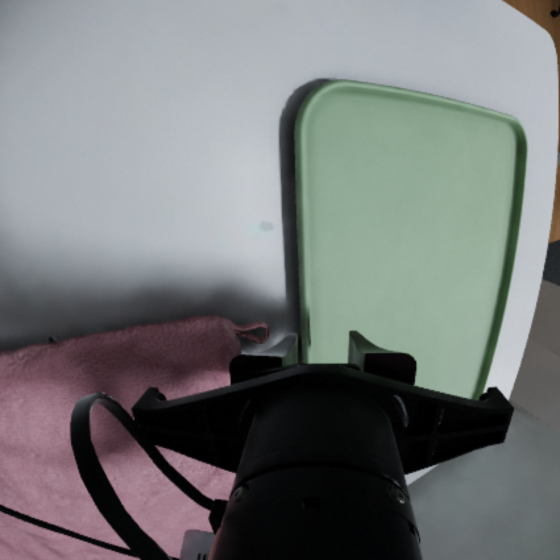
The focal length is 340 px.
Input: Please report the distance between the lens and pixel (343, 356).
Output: 26.0 centimeters or so.
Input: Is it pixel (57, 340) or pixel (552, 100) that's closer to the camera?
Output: That's pixel (57, 340).
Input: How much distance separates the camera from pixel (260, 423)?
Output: Close to 11.0 centimeters.
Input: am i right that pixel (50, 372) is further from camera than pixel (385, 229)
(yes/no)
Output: no
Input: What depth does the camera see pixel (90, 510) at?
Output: 20.0 centimeters.
